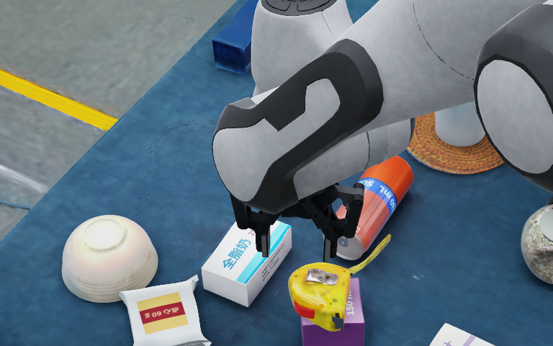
Operator: How far do you reckon the yellow tape measure near column 325, row 282 is from pixel column 247, row 74 in centimeters? Round it. Number only.
Robot: 47
Operator: Please report the distance between the lens and the yellow tape measure near column 325, row 282. Report lengths in centimeters. Round it. Number only.
Robot: 134
Operator: Along the viewing direction, how far away is pixel column 143, row 43 in centimeters? Round it. Number only.
Robot: 294
Operator: Find the depth of pixel column 432, row 135. Report lengths in centimeters. Round it. Number only.
Robot: 162
